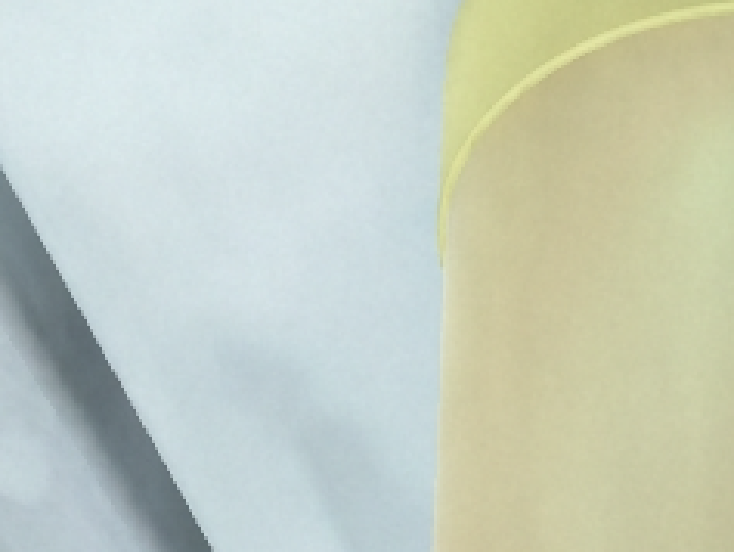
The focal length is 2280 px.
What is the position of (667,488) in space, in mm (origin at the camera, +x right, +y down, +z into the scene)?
(34, 24, 257)

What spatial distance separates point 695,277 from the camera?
0.276m

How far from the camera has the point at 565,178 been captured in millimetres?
300

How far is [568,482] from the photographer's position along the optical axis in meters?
0.266

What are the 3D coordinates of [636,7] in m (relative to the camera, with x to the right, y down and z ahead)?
(0.037, -0.037, 0.312)

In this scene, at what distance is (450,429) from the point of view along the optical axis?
0.983ft

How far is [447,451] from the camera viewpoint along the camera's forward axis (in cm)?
29.9

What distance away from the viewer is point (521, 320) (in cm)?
29.1

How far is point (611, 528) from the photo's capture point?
257mm

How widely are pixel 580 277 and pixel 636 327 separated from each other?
0.014 meters

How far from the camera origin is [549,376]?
28.0 centimetres

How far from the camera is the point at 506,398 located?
28.5 centimetres

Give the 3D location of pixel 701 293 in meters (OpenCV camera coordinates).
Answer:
(0.041, 0.002, 0.274)

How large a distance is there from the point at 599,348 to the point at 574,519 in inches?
0.96
